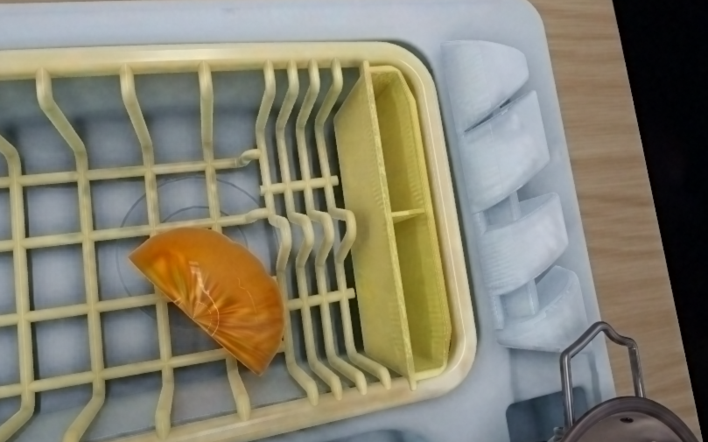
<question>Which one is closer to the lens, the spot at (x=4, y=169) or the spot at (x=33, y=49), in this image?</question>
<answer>The spot at (x=33, y=49).</answer>
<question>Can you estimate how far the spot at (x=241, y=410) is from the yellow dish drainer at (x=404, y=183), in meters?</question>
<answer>~0.099 m.</answer>
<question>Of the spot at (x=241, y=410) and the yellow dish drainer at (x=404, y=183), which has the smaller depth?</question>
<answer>The spot at (x=241, y=410).</answer>
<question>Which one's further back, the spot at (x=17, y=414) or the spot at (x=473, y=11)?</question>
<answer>The spot at (x=473, y=11).</answer>
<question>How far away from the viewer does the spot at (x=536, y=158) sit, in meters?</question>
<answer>~0.193 m.</answer>
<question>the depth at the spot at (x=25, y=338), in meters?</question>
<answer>~0.200 m.</answer>
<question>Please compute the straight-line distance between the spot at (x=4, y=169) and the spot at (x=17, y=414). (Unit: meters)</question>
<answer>~0.095 m.</answer>
